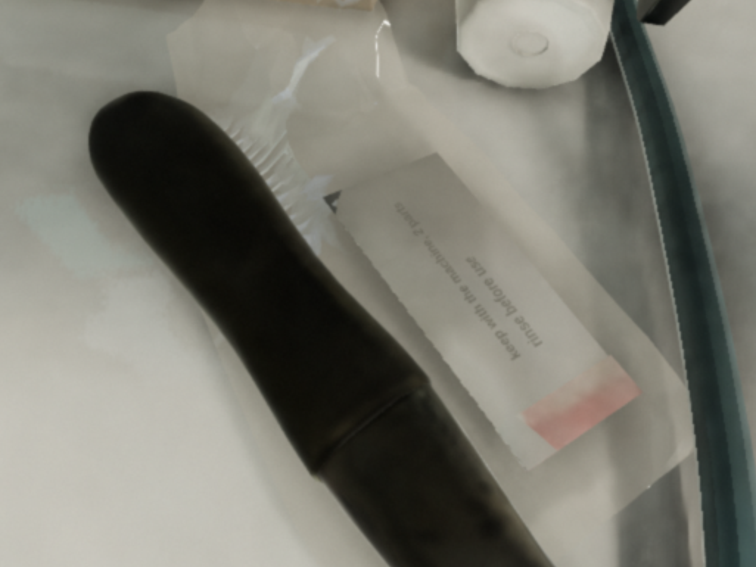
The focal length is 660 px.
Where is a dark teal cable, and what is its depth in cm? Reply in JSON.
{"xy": [730, 483], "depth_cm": 10.3}
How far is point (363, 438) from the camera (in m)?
0.090
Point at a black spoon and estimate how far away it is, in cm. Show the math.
Pixel: (417, 445)
Edge pixels: (263, 399), (375, 318)
Apparent size = √((375 − 263)² + (399 − 318)²) = 138 px
True size ≈ 2.0 cm
Distance = focal length × true size ÷ apparent size = 660 × 2.0 ÷ 138 = 9.6 cm
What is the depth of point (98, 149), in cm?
14.9
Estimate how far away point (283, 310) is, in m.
0.104
